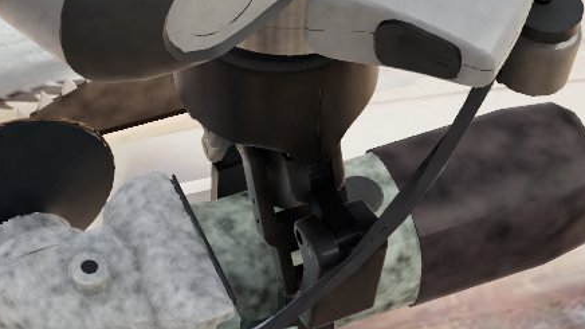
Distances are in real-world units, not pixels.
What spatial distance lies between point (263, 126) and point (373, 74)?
0.150 ft

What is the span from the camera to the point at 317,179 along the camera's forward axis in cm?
115.6

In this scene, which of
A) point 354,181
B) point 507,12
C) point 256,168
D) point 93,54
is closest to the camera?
point 93,54

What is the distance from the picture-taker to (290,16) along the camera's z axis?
1.073 m

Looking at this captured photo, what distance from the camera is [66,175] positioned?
1.260 m

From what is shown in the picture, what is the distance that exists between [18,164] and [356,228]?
0.163 meters

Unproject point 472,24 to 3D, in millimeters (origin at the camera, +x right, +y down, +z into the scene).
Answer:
(61, -47, 1071)

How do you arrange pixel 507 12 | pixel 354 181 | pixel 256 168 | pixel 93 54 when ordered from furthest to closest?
pixel 354 181
pixel 256 168
pixel 507 12
pixel 93 54

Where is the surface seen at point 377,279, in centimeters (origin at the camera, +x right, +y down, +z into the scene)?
(3.1, 4.2, 117.1)

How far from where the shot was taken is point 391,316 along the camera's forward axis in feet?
4.398

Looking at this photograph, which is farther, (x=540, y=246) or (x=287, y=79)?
(x=540, y=246)

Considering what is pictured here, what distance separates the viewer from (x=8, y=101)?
1.437 metres

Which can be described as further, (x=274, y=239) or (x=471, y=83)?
(x=274, y=239)

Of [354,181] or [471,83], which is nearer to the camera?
[471,83]

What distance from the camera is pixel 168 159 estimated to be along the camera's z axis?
138.6cm

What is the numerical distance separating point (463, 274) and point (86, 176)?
0.155m

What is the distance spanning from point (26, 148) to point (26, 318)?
0.071 m

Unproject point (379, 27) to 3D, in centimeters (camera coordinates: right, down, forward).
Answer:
(2.9, -4.6, 107.1)

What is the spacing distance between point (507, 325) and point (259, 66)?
0.892 ft

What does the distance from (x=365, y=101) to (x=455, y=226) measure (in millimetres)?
113

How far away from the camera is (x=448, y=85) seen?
4.628ft

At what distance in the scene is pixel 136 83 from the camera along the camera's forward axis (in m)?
1.409

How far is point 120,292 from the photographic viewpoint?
3.985 feet
